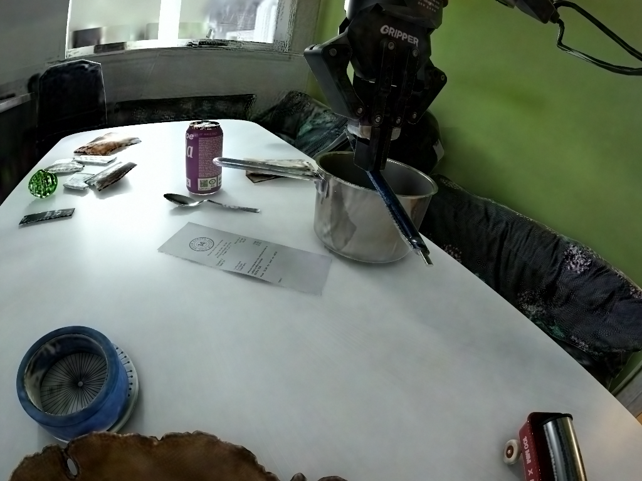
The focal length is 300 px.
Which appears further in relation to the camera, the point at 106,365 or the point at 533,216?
the point at 533,216

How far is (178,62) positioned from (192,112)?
1.176ft

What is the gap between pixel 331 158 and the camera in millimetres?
446

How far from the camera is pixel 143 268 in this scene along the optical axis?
31.2 cm

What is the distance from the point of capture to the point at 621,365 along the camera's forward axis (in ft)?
1.40

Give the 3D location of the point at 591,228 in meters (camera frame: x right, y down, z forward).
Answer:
(0.769, -0.035, 0.613)

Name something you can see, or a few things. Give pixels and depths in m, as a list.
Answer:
- blue ring (54, 344): 0.169 m
- shiny metal cylinder (557, 462): 0.122 m
- small utensil (189, 201): 0.463 m
- pen (389, 199): 0.228 m
- purple soda can (204, 143): 0.444 m
- steel pot (360, 218): 0.356 m

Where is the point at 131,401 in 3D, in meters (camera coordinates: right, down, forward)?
(-0.142, 0.120, 0.172)

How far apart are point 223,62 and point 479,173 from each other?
5.147 feet

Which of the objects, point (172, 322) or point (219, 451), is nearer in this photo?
point (219, 451)

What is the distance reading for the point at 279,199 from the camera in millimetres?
525

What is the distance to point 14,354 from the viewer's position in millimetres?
165

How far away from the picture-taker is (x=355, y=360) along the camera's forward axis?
0.26 meters

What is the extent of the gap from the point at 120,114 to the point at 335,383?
1.72 m

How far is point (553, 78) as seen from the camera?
626 mm

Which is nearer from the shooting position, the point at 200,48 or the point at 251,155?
the point at 251,155

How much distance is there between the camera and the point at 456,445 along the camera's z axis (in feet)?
0.61

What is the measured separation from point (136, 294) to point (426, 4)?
0.37 metres
